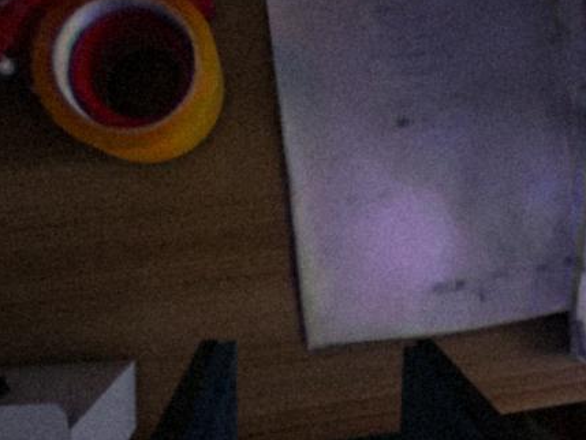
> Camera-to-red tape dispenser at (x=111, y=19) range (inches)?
approx. 10.0 in
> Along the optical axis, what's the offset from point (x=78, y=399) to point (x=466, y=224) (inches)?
approx. 3.2 in
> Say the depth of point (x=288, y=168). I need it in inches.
approx. 11.5 in
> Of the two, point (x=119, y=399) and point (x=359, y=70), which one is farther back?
point (x=359, y=70)
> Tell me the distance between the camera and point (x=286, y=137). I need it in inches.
approx. 11.5 in
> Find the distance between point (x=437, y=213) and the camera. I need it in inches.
approx. 11.9 in
